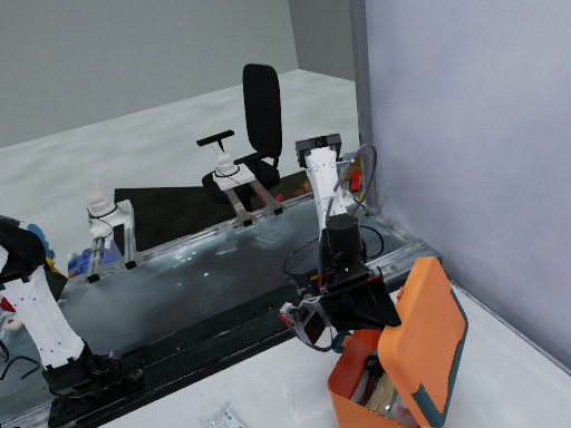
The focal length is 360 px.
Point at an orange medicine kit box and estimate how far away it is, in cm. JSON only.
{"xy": [443, 327], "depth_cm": 54.9}
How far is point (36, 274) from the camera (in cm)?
64.3
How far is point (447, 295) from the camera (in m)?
0.584
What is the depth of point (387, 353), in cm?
45.8
